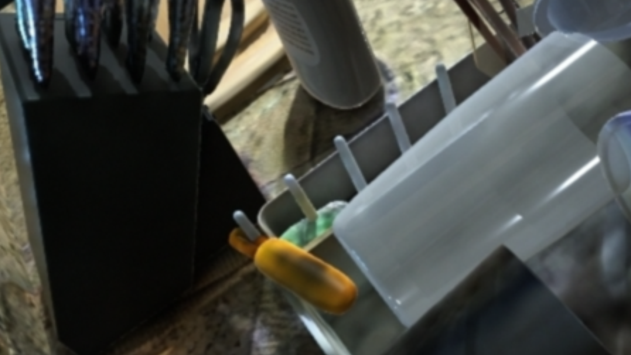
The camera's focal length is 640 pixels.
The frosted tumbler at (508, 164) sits 325 mm from the camera.
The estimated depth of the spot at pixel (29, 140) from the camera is 383 mm.
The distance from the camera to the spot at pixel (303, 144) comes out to 582 mm.
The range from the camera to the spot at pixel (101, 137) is 404 mm.
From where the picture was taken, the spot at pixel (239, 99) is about 641 mm away.
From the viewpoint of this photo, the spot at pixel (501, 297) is 268 mm away.
